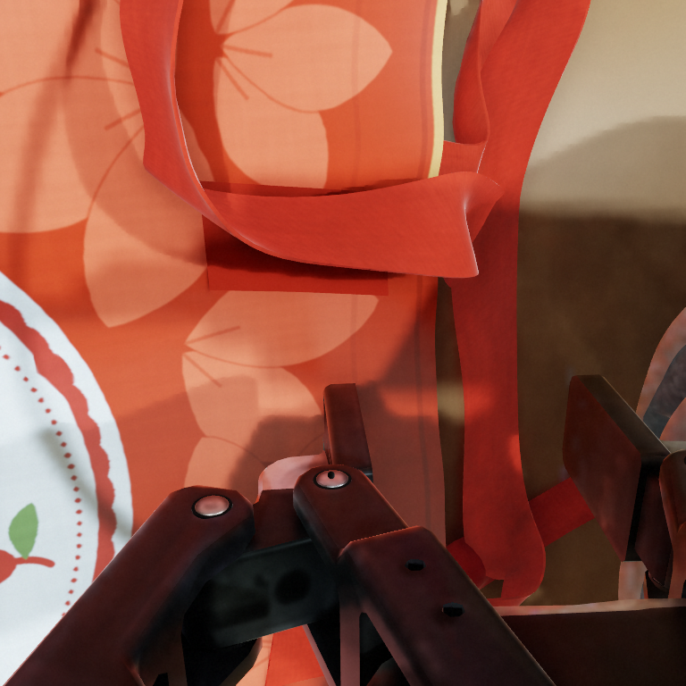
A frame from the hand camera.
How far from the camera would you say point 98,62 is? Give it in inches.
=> 5.9 inches
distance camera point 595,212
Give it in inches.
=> 8.4 inches
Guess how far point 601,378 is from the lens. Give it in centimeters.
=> 16.3 centimeters
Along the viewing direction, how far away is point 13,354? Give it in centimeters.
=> 16.5 centimeters
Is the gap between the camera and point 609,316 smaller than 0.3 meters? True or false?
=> true
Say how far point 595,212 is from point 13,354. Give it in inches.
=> 5.9 inches
